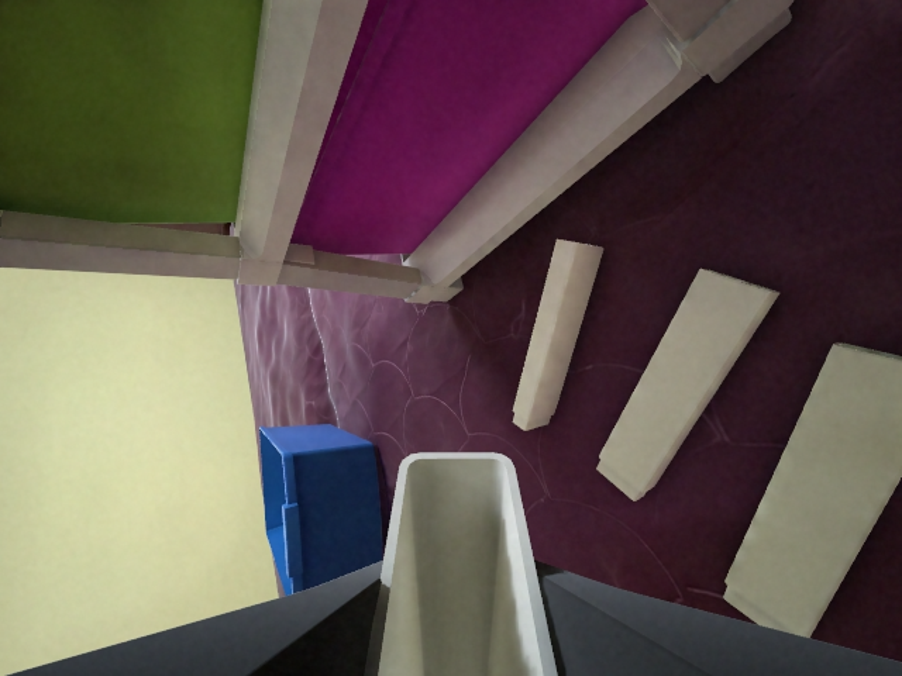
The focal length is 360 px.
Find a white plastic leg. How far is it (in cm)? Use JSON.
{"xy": [579, 279], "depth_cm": 28.0}
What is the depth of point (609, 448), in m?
0.270
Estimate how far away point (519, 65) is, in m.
0.220
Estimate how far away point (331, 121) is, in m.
0.425
